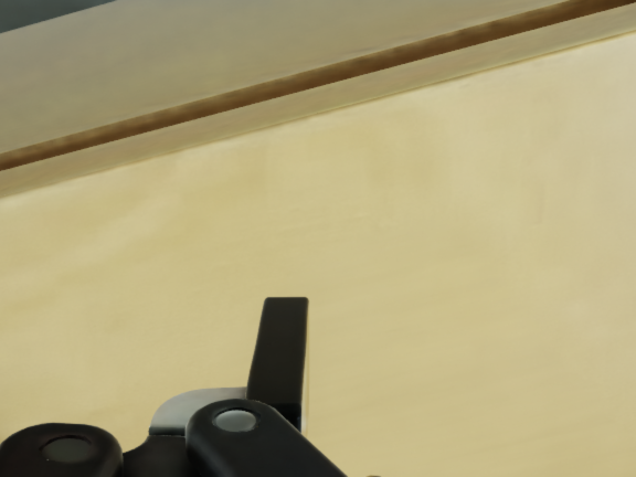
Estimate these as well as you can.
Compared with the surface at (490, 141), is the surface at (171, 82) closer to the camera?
no

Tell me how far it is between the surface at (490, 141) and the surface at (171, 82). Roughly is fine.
0.11 m

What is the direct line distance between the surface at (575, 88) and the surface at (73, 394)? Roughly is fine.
0.15 m

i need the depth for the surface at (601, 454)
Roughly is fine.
0.27 m

